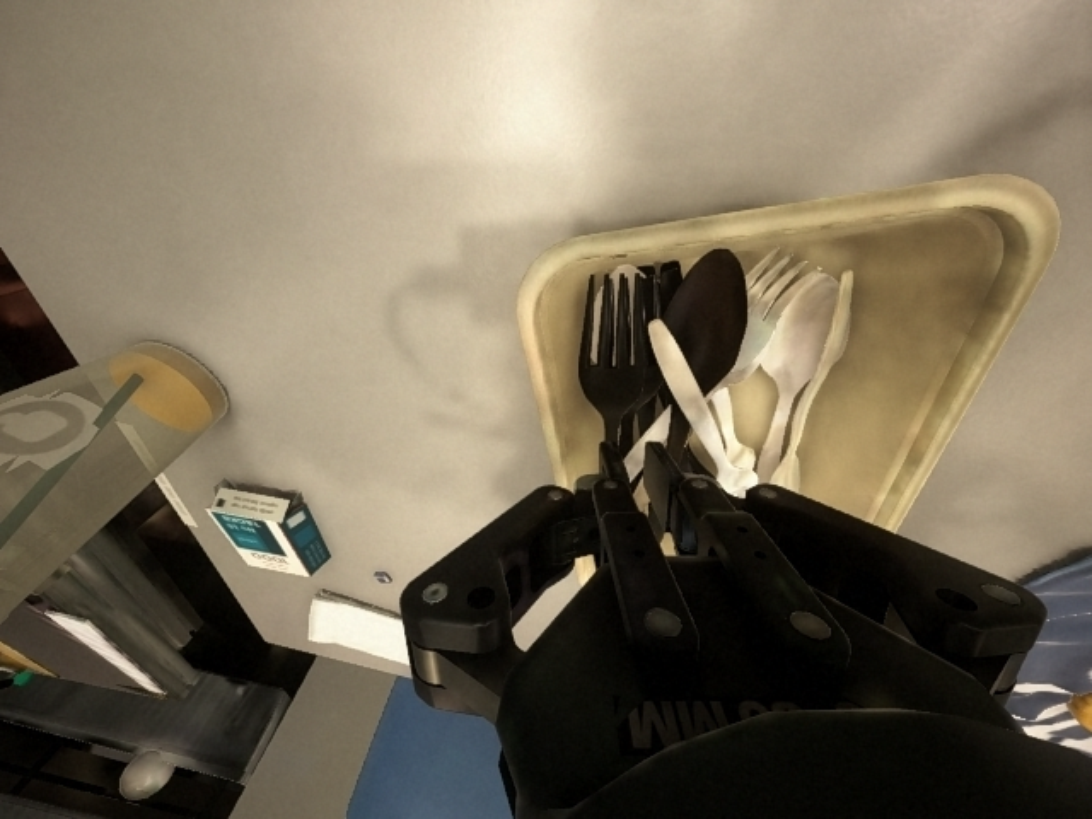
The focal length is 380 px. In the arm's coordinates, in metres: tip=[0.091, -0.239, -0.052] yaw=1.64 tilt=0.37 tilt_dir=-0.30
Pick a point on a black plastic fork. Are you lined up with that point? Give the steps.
Black plastic fork: pixel (608, 398)
Going straight down, the gripper lands at: (627, 416)
Gap right in the picture ≈ -0.011 m
Gap up in the picture ≈ 0.024 m
Picture right, in the arm's axes = (cos(yaw), sin(yaw)) = (cos(1.64), sin(1.64)) = (-0.069, 0.998)
Picture up, in the arm's axes = (-sin(yaw), cos(yaw)) = (-0.998, -0.069)
Move = gap right × picture right + gap up × picture up = -0.011 × (-0.069, 0.998) + 0.024 × (-0.998, -0.069) = (-0.023, -0.013) m
New position = tip + move = (0.091, -0.239) + (-0.023, -0.013) = (0.068, -0.252) m
Length of the move = √((-0.023)² + (-0.013)²) = 0.026 m
Lined up (within 0.02 m)? 0.026 ≥ 0.02, so no
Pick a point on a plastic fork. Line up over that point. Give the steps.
Plastic fork: pixel (753, 338)
Going straight down, the gripper lands at: (627, 416)
Gap right in the picture ≈ 0.047 m
Gap up in the picture ≈ 0.045 m
Picture right, in the arm's axes = (cos(yaw), sin(yaw)) = (cos(1.64), sin(1.64)) = (-0.069, 0.998)
Picture up, in the arm's axes = (-sin(yaw), cos(yaw)) = (-0.998, -0.069)
Move = gap right × picture right + gap up × picture up = 0.047 × (-0.069, 0.998) + 0.045 × (-0.998, -0.069) = (-0.048, 0.044) m
New position = tip + move = (0.091, -0.239) + (-0.048, 0.044) = (0.043, -0.195) m
Length of the move = √((-0.048)² + 0.044²) = 0.065 m
Lined up already (within 0.02 m)? 0.065 ≥ 0.02, so no
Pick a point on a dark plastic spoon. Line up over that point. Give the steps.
Dark plastic spoon: pixel (705, 342)
Going straight down, the gripper lands at: (627, 416)
Gap right in the picture ≈ 0.029 m
Gap up in the picture ≈ 0.043 m
Picture right, in the arm's axes = (cos(yaw), sin(yaw)) = (cos(1.64), sin(1.64)) = (-0.069, 0.998)
Picture up, in the arm's axes = (-sin(yaw), cos(yaw)) = (-0.998, -0.069)
Move = gap right × picture right + gap up × picture up = 0.029 × (-0.069, 0.998) + 0.043 × (-0.998, -0.069) = (-0.045, 0.026) m
New position = tip + move = (0.091, -0.239) + (-0.045, 0.026) = (0.046, -0.213) m
Length of the move = √((-0.045)² + 0.026²) = 0.052 m
Lined up already (within 0.02 m)? 0.052 ≥ 0.02, so no
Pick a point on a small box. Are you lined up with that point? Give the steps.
Small box: pixel (287, 550)
Going straight down, the gripper lands at: (627, 416)
Gap right in the picture ≈ -0.274 m
Gap up in the picture ≈ -0.166 m
Picture right, in the arm's axes = (cos(yaw), sin(yaw)) = (cos(1.64), sin(1.64)) = (-0.069, 0.998)
Picture up, in the arm's axes = (-sin(yaw), cos(yaw)) = (-0.998, -0.069)
Move = gap right × picture right + gap up × picture up = -0.274 × (-0.069, 0.998) + (-0.166) × (-0.998, -0.069) = (0.185, -0.262) m
New position = tip + move = (0.091, -0.239) + (0.185, -0.262) = (0.276, -0.501) m
Length of the move = √(0.185² + (-0.262)²) = 0.321 m
Lined up (within 0.02 m)? 0.321 ≥ 0.02, so no
